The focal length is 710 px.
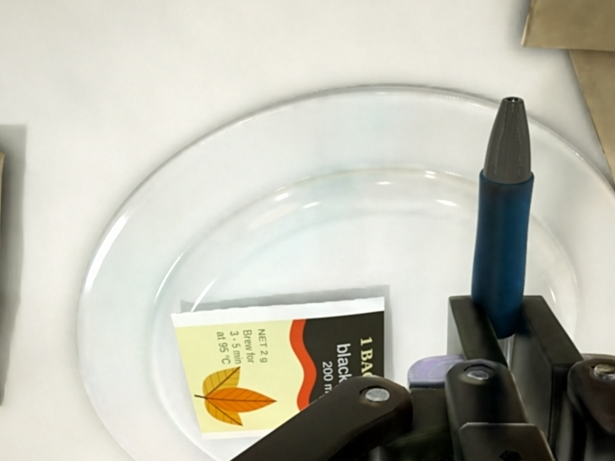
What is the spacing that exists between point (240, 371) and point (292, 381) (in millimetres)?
17

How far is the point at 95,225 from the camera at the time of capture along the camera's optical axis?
0.691 feet

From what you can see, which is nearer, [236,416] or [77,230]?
[77,230]

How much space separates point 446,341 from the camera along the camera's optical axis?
9.02 inches

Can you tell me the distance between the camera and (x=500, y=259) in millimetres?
149

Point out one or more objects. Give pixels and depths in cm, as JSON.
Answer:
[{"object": "pen", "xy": [504, 207], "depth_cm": 14.3}]

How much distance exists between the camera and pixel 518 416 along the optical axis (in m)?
0.108

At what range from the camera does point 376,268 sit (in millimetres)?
212

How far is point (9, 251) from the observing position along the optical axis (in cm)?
21.4

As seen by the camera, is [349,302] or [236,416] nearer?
[349,302]

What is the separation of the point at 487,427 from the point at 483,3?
121mm

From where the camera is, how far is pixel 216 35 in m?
0.183

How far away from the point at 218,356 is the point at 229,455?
0.052 meters

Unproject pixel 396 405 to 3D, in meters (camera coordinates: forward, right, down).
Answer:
(0.114, 0.014, 0.029)

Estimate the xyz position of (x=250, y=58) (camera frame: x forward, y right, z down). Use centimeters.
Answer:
(18.6, -1.4, -4.4)

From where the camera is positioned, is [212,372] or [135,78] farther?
[212,372]

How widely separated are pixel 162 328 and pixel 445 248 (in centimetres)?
9.1

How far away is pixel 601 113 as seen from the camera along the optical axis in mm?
197
